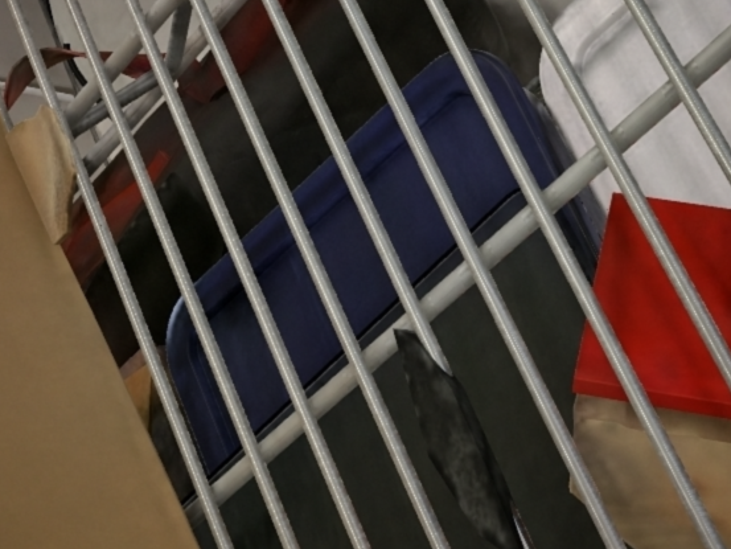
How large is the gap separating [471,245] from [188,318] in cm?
68.0

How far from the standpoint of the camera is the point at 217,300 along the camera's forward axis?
103.5cm

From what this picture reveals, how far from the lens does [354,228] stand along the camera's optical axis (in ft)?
3.173

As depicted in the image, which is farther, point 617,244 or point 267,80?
point 267,80

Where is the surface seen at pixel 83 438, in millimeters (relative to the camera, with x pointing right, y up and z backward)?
(-68, -40, -448)

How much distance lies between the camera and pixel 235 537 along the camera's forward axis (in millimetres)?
1002

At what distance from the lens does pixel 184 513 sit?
0.441m

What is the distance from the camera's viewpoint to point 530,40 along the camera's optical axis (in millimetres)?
1327

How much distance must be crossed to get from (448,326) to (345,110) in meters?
0.310

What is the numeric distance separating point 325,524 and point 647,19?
0.628m

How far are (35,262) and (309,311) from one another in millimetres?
517

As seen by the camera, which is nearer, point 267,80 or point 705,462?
point 705,462

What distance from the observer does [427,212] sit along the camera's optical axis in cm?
93.1

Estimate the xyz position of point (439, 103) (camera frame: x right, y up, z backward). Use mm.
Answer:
(37, 84, -919)

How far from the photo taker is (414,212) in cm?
93.7

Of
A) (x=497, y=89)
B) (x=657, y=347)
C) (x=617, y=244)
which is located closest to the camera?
(x=657, y=347)

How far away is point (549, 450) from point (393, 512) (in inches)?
4.11

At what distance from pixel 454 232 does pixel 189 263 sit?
79.1 cm

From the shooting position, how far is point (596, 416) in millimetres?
526

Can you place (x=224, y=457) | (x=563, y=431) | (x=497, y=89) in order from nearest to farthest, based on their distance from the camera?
(x=563, y=431) → (x=497, y=89) → (x=224, y=457)

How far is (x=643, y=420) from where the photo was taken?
35.2 centimetres

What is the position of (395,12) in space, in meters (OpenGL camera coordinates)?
(0.019, 0.167, -1.185)
